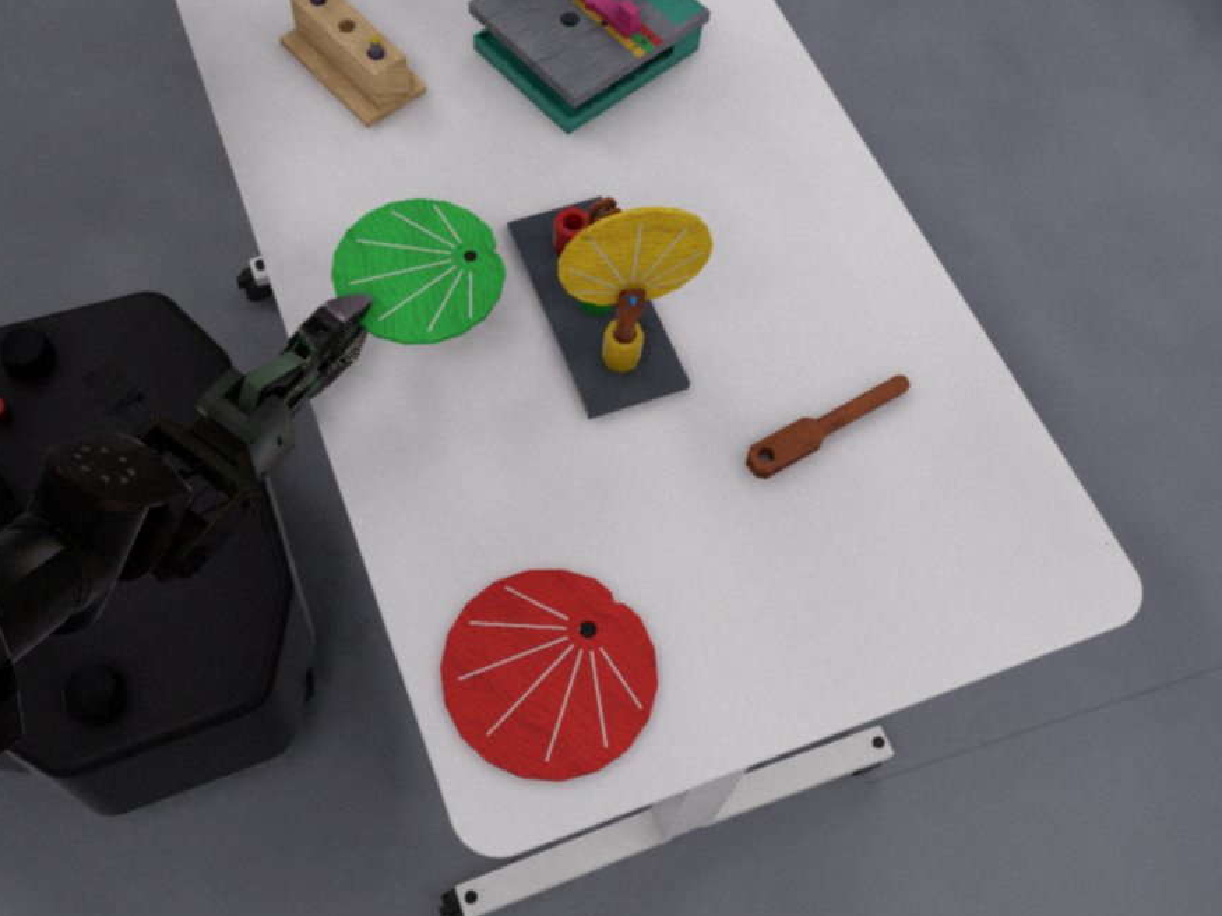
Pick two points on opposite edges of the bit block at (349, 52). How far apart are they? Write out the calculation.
Physical size ~ 8.2 cm
Edge pixels: (320, 82), (375, 26)
Size in the image = sqrt((375 - 320)**2 + (82 - 26)**2) = 78 px
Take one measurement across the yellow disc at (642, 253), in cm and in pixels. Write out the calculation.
Physical size ~ 12.5 cm
Edge pixels: (558, 265), (712, 244)
Size in the image = sqrt((712 - 558)**2 + (265 - 244)**2) = 155 px
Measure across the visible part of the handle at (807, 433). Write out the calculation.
Physical size ~ 16.7 cm
Edge pixels: (748, 467), (907, 379)
Size in the image = sqrt((907 - 748)**2 + (467 - 379)**2) = 182 px
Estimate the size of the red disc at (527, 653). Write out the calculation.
Physical size ~ 17.2 cm
Edge pixels: (472, 599), (625, 751)
Size in the image = sqrt((625 - 472)**2 + (751 - 599)**2) = 216 px
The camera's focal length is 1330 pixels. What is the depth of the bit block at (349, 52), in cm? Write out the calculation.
Distance = focal length * physical size / size in the image = 1330 * 8.2 / 78 = 139.8 cm
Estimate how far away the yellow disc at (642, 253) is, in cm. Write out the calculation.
Distance = focal length * physical size / size in the image = 1330 * 12.5 / 155 = 107.3 cm
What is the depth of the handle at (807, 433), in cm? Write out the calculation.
Distance = focal length * physical size / size in the image = 1330 * 16.7 / 182 = 122.0 cm
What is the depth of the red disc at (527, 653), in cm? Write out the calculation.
Distance = focal length * physical size / size in the image = 1330 * 17.2 / 216 = 105.9 cm
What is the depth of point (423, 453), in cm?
116.2
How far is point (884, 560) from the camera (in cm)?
111.4
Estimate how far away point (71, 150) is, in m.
2.318
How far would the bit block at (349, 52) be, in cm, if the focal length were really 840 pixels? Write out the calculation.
Distance = focal length * physical size / size in the image = 840 * 8.2 / 78 = 88.3 cm
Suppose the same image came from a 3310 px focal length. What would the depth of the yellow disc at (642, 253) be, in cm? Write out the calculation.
Distance = focal length * physical size / size in the image = 3310 * 12.5 / 155 = 266.9 cm
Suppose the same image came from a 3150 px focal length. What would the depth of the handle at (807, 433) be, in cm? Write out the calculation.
Distance = focal length * physical size / size in the image = 3150 * 16.7 / 182 = 289.0 cm
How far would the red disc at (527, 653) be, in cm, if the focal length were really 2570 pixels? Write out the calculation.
Distance = focal length * physical size / size in the image = 2570 * 17.2 / 216 = 204.6 cm
